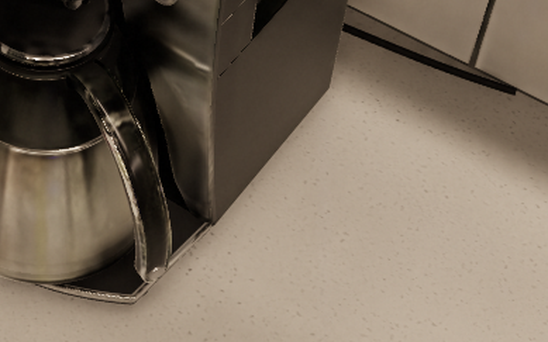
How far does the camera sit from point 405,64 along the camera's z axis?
49.55 inches

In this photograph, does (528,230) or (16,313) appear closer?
(16,313)

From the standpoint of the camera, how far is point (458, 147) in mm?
1218

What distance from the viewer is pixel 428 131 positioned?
1.22 metres

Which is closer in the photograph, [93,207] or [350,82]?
[93,207]

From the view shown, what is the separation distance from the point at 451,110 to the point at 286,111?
0.473 ft

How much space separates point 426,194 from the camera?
1190mm

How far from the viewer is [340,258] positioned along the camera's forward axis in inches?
45.32

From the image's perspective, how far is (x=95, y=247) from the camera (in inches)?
42.32

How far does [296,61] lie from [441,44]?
181 mm

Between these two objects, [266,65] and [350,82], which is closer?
[266,65]

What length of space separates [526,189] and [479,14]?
132 mm

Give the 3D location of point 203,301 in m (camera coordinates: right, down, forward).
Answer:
(-0.048, 0.089, 1.119)

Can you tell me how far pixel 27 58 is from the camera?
3.145ft

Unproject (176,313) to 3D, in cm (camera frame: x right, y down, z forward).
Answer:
(-6.5, 9.6, 111.2)

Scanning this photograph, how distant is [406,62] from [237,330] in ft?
0.89

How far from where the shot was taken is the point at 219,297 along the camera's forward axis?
1.12 metres
